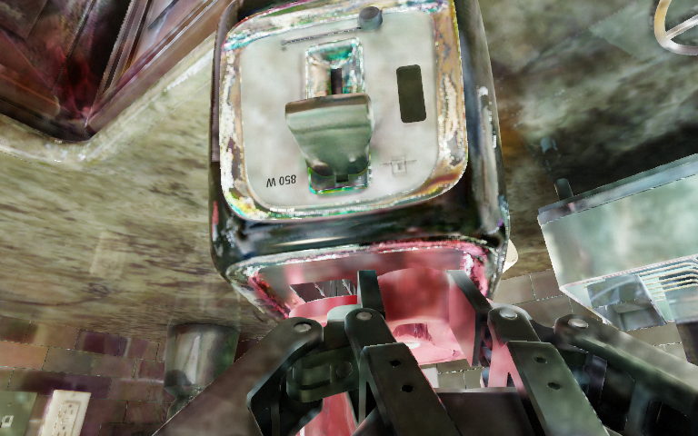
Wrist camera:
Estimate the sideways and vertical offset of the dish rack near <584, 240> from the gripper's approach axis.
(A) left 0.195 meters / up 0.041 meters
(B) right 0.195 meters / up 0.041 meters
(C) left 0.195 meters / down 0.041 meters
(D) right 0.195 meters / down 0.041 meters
D
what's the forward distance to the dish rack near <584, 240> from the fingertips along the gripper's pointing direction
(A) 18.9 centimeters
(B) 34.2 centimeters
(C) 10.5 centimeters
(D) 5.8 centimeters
A
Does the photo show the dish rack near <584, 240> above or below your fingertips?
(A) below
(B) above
B
